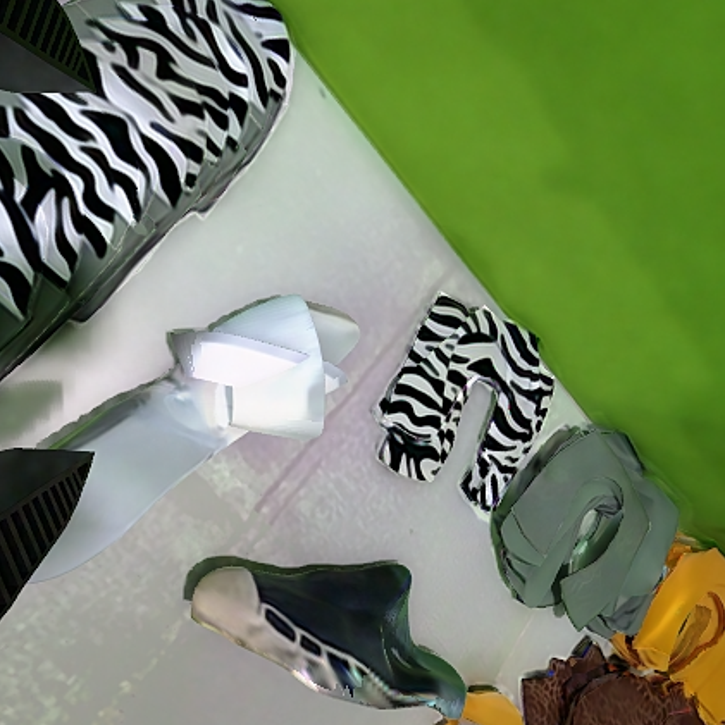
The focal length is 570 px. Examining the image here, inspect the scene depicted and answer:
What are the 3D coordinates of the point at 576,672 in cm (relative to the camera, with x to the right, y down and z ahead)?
(19.9, 28.5, 56.1)

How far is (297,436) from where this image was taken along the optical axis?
37.6 cm

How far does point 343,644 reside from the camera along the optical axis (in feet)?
1.242

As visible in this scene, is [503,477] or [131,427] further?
[503,477]

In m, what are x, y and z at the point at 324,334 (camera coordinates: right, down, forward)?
(-0.027, -0.021, 0.406)

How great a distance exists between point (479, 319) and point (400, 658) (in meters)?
0.268

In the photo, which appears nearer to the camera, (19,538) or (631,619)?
(19,538)

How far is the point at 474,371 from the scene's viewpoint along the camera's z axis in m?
0.492

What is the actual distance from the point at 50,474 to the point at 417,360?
1.155 ft

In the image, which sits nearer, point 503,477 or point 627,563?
point 503,477

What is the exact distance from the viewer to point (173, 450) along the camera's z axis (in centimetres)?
33.2

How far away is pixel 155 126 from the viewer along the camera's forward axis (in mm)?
369

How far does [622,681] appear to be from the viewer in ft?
1.810

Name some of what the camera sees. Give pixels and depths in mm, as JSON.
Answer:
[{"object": "white sandal", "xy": [267, 390], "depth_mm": 350}]

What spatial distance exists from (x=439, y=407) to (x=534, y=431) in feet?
0.347

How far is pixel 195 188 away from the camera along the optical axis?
38.5cm

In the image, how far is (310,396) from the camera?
350 millimetres

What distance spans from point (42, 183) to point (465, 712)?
0.496 metres
